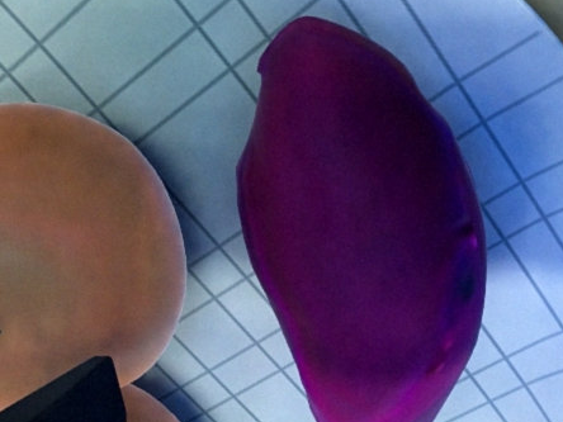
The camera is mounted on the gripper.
Could you tell me how long the purple sweet potato is in the real world? Use centimetres.
Answer: 9.7
How wide is the purple sweet potato from the gripper's point of view? Use centimetres.
Answer: 5.2
I want to know how far the orange at [86, 264] is from the camera. Use centimetres.
Answer: 14.7
